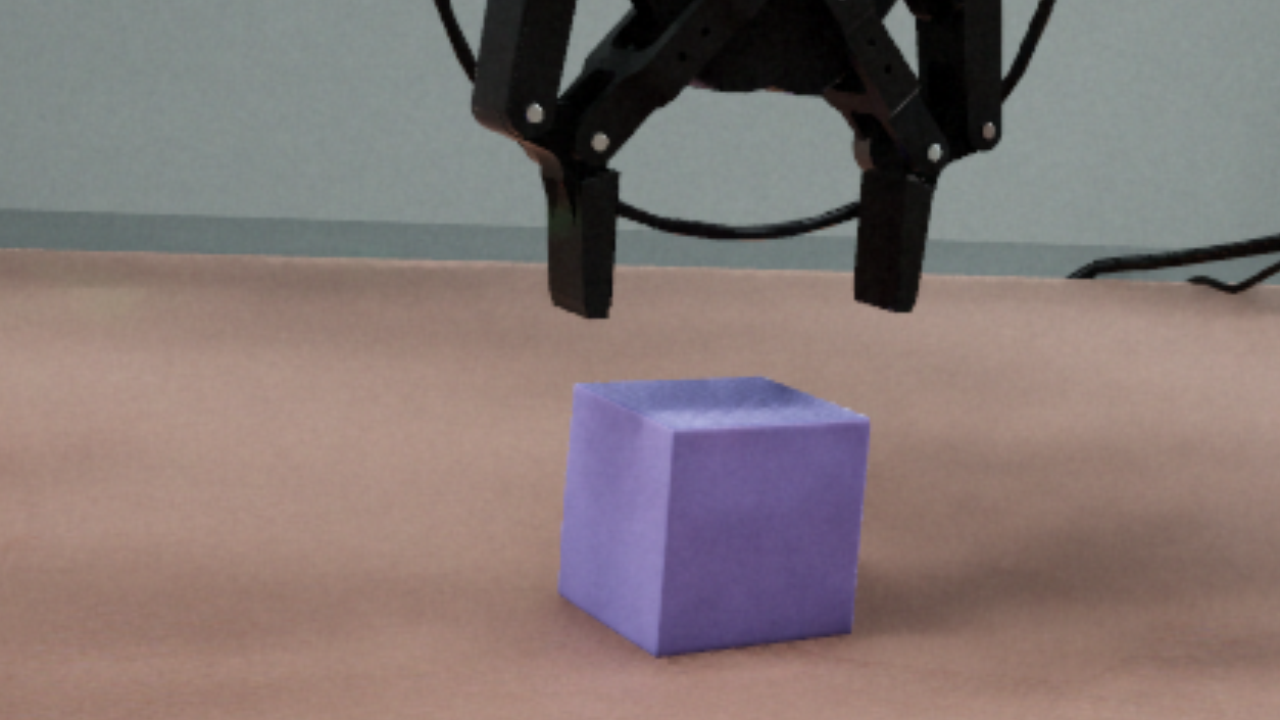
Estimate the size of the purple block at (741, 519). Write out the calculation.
Physical size ≈ 8.3 cm
Edge pixels: (563, 505), (860, 530)
Apparent size = sqrt((860 - 563)^2 + (530 - 505)^2) = 298 px
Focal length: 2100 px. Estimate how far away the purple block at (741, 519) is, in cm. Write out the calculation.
Distance = focal length * physical size / apparent size = 2100 * 8.3 / 298 = 58.5 cm
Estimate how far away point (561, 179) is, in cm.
52.7
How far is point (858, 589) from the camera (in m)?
0.61
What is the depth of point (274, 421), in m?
0.77
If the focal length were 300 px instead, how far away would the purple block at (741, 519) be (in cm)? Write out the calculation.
Distance = focal length * physical size / apparent size = 300 * 8.3 / 298 = 8.4 cm
